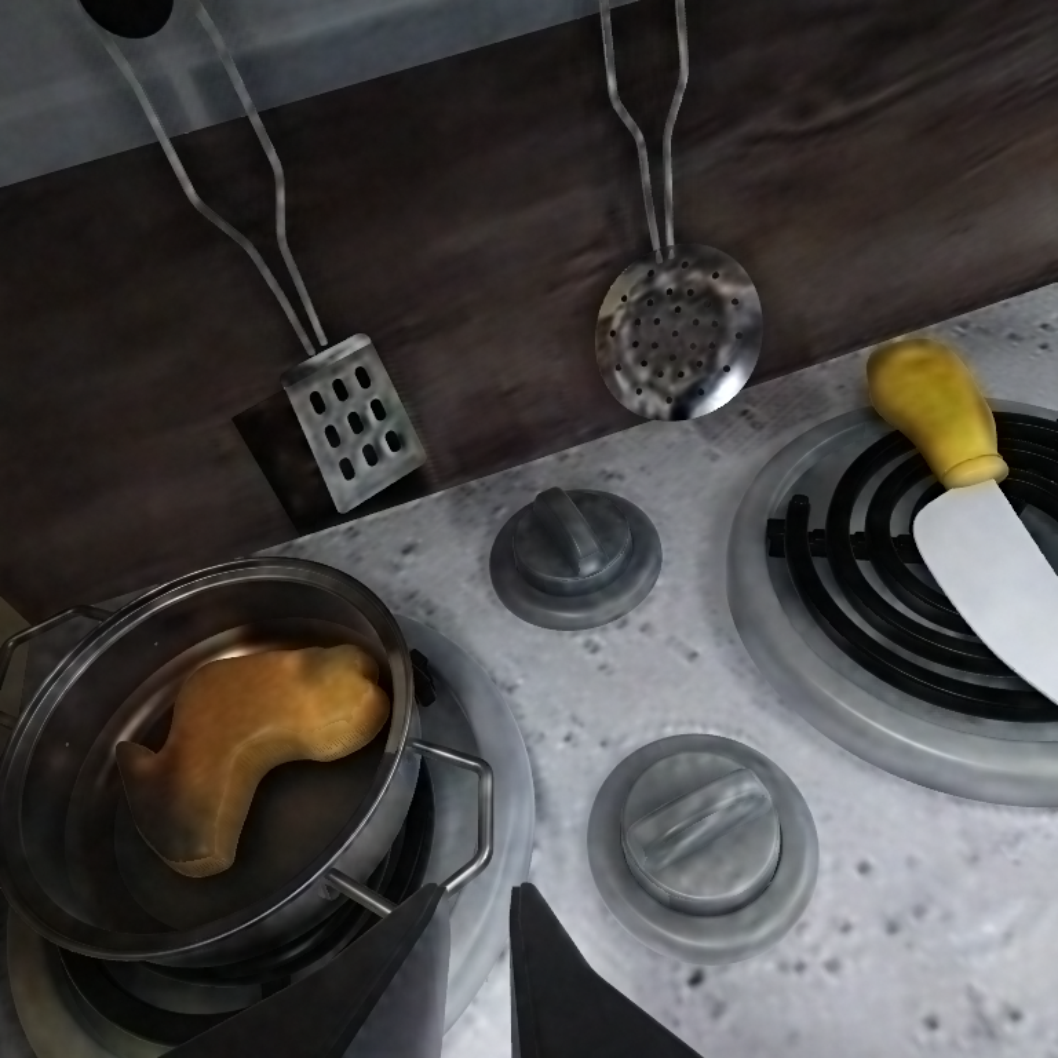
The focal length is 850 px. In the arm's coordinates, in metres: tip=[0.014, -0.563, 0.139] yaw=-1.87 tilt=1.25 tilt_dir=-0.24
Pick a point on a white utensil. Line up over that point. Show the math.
White utensil: pixel (940, 407)
Where the gripper would land: (573, 1050)
Gap right in the picture ≈ 0.113 m
Gap up in the picture ≈ 0.149 m
Picture right, in the arm's axes = (cos(yaw), sin(yaw)) = (cos(-1.87), sin(-1.87)) = (-0.295, -0.956)
Picture up, in the arm's axes = (-sin(yaw), cos(yaw)) = (0.956, -0.295)
Move = gap right × picture right + gap up × picture up = 0.113 × (-0.295, -0.956) + 0.149 × (0.956, -0.295) = (0.109, -0.152) m
Goal = tip + move = (0.014, -0.563) + (0.109, -0.152) = (0.123, -0.715) m
Length of the move = √(0.109² + (-0.152)²) = 0.187 m
Lined up before moving (within 0.02 m)? 0.187 ≥ 0.02, so no
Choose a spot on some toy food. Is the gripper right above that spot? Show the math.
Toy food: pixel (236, 734)
Where the gripper would land: (573, 1050)
Gap right in the picture ≈ -0.073 m
Gap up in the picture ≈ 0.059 m
Picture right, in the arm's axes = (cos(yaw), sin(yaw)) = (cos(-1.87), sin(-1.87)) = (-0.295, -0.956)
Picture up, in the arm's axes = (-sin(yaw), cos(yaw)) = (0.956, -0.295)
Move = gap right × picture right + gap up × picture up = -0.073 × (-0.295, -0.956) + 0.059 × (0.956, -0.295) = (0.078, 0.052) m
Goal = tip + move = (0.014, -0.563) + (0.078, 0.052) = (0.092, -0.511) m
Length of the move = √(0.078² + 0.052²) = 0.094 m
Lined up (within 0.02 m)? 0.094 ≥ 0.02, so no
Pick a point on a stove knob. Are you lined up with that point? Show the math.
Stove knob: pixel (697, 868)
Where the gripper would land: (573, 1050)
Gap right in the picture ≈ 0.031 m
Gap up in the picture ≈ 0.033 m
Picture right, in the arm's axes = (cos(yaw), sin(yaw)) = (cos(-1.87), sin(-1.87)) = (-0.295, -0.956)
Picture up, in the arm's axes = (-sin(yaw), cos(yaw)) = (0.956, -0.295)
Move = gap right × picture right + gap up × picture up = 0.031 × (-0.295, -0.956) + 0.033 × (0.956, -0.295) = (0.022, -0.039) m
Goal = tip + move = (0.014, -0.563) + (0.022, -0.039) = (0.036, -0.602) m
Length of the move = √(0.022² + (-0.039)²) = 0.045 m
Lined up (within 0.02 m)? 0.045 ≥ 0.02, so no
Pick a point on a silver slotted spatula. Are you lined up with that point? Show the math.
Silver slotted spatula: pixel (323, 378)
Where the gripper would land: (573, 1050)
Gap right in the picture ≈ -0.056 m
Gap up in the picture ≈ 0.151 m
Picture right, in the arm's axes = (cos(yaw), sin(yaw)) = (cos(-1.87), sin(-1.87)) = (-0.295, -0.956)
Picture up, in the arm's axes = (-sin(yaw), cos(yaw)) = (0.956, -0.295)
Move = gap right × picture right + gap up × picture up = -0.056 × (-0.295, -0.956) + 0.151 × (0.956, -0.295) = (0.161, 0.009) m
Goal = tip + move = (0.014, -0.563) + (0.161, 0.009) = (0.175, -0.554) m
Length of the move = √(0.161² + 0.009²) = 0.161 m
Lined up (within 0.02 m)? 0.161 ≥ 0.02, so no
